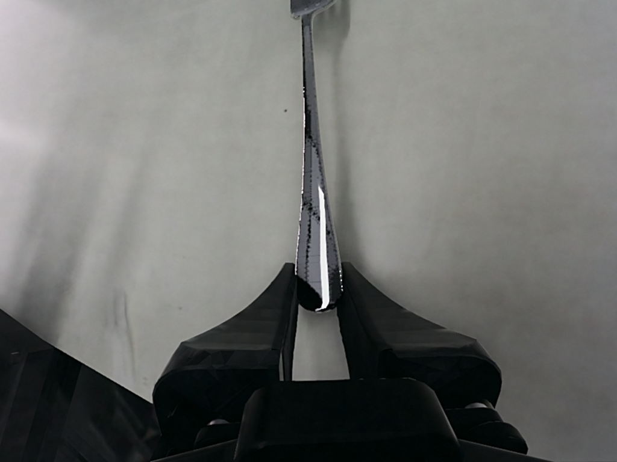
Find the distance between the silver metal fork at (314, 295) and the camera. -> That's 10.3 cm.
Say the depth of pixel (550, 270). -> Close to 10.2 cm.
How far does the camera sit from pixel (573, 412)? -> It's about 9.4 cm away.
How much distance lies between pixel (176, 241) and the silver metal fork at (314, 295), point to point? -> 11.7 cm or so.
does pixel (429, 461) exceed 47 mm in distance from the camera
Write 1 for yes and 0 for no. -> 0
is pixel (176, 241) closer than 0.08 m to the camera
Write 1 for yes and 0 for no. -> 0
